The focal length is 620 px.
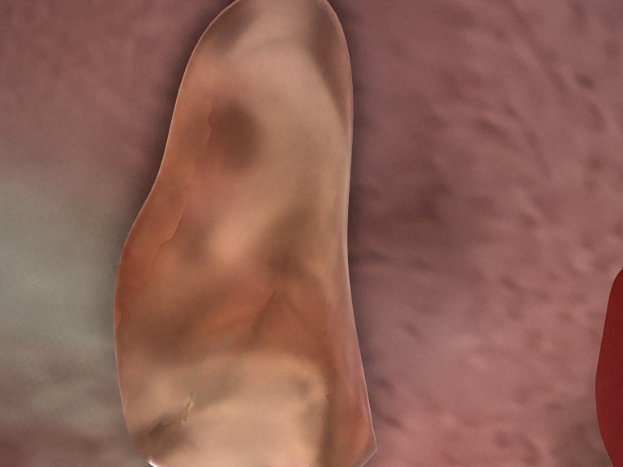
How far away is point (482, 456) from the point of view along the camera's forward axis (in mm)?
168

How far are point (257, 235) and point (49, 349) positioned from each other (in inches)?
2.44

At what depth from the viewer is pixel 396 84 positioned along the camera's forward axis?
0.146 meters

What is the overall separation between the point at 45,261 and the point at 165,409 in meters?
0.050

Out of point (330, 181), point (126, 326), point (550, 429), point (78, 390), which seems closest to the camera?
point (126, 326)

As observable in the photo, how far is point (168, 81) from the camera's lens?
13.5 centimetres

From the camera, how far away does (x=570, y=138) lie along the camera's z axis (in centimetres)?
15.7

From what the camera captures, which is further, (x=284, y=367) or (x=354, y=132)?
(x=354, y=132)

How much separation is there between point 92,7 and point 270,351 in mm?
81

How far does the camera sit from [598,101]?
0.157m

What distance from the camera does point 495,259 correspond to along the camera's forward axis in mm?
159

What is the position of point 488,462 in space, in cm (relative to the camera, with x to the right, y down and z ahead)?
(4.9, 6.3, 16.9)

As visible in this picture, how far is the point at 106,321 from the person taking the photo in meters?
0.141

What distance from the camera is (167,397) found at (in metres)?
0.106

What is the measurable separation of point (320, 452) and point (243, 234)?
4.7 cm

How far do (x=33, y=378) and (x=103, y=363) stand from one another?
1.5 cm

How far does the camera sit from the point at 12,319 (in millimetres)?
137

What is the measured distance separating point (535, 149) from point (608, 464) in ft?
0.311

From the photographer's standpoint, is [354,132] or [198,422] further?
[354,132]

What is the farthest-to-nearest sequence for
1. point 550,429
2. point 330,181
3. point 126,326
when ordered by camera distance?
point 550,429 > point 330,181 > point 126,326

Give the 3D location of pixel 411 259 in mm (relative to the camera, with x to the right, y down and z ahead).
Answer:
(25, 6, 154)

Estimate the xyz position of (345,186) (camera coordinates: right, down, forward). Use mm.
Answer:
(7, -10, 131)

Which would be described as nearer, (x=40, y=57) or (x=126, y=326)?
(x=126, y=326)
